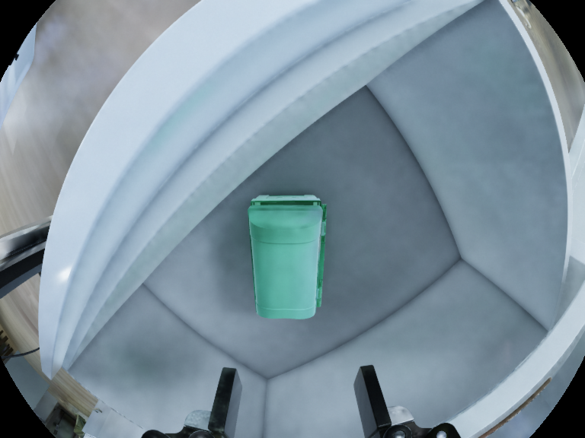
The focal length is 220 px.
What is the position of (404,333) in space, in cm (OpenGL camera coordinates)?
(18.1, -18.6, -29.7)

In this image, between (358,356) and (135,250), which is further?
(358,356)

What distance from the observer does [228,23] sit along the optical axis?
2.7 centimetres

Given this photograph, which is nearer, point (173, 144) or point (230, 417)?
point (173, 144)

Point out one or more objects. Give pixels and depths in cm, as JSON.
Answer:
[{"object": "green storage box", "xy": [278, 218], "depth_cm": 20.7}]

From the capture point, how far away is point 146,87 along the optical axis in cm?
3.0

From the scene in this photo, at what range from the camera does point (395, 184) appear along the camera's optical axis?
0.28 m

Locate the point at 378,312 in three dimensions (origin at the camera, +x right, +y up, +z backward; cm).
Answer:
(14.9, -16.2, -34.4)

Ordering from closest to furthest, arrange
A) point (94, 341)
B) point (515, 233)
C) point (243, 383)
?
point (515, 233)
point (94, 341)
point (243, 383)

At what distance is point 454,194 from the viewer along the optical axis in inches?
8.99

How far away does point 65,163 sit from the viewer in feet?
1.21

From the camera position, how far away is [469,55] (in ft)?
0.27

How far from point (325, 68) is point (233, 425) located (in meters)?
0.14

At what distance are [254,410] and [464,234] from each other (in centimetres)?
47.6

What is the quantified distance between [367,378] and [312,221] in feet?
0.47

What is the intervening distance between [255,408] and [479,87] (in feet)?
1.78

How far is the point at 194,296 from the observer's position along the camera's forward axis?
1.083 feet

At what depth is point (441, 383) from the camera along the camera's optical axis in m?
0.18
